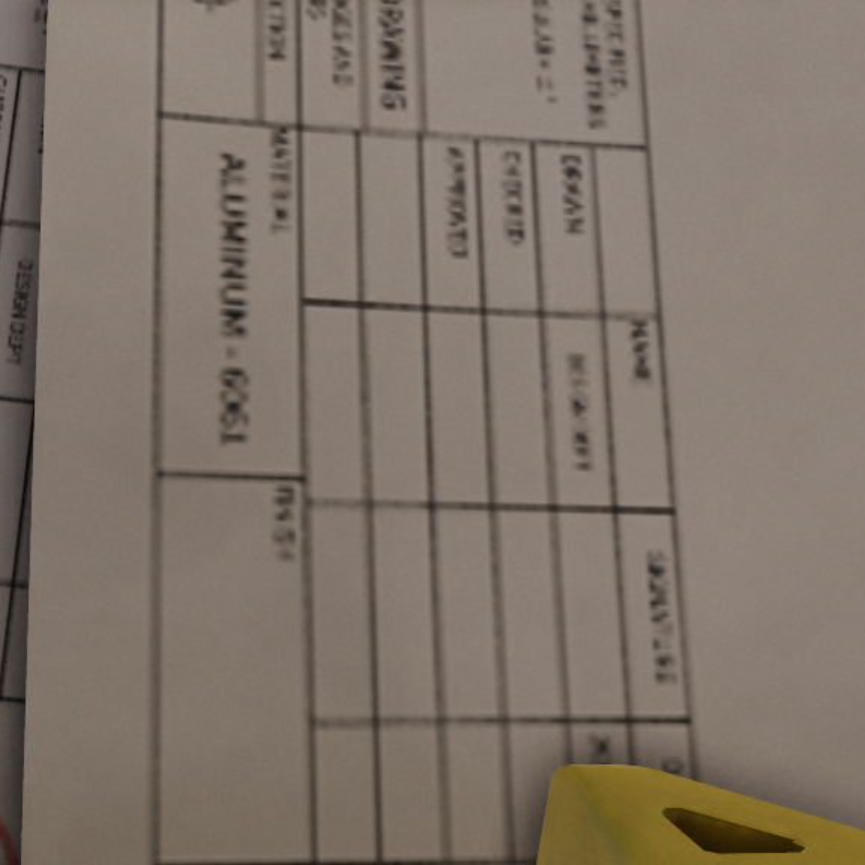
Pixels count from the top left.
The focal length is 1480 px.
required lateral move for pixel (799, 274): right
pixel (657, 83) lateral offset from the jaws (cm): right: 3.8
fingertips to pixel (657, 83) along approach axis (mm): 43
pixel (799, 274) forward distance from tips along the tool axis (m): 0.034
